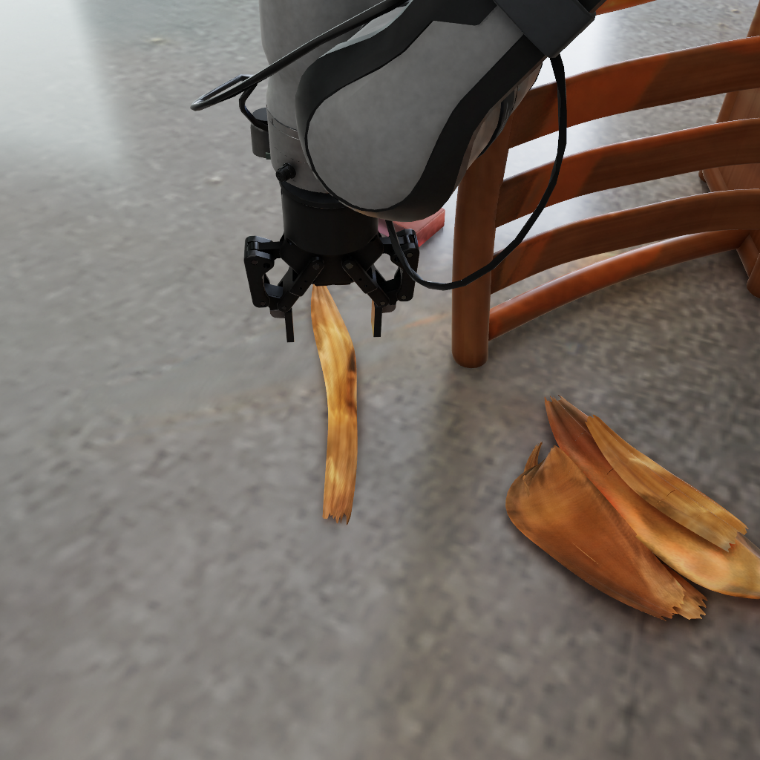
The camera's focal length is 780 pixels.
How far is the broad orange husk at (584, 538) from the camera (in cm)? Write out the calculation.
True size ≈ 16.2 cm
Opposite edges: (524, 472), (655, 616)
Size in the image = √((655 - 524)² + (616 - 472)²) = 195 px
Distance = focal length · true size / size in the image = 780 · 16.2 / 195 = 64.8 cm
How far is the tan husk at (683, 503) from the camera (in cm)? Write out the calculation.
True size ≈ 14.0 cm
Opposite edges: (593, 438), (734, 540)
Size in the image = √((734 - 593)² + (540 - 438)²) = 174 px
Distance = focal length · true size / size in the image = 780 · 14.0 / 174 = 62.8 cm
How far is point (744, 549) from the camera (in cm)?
62.1
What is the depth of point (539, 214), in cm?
43.6
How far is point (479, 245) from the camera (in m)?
0.68
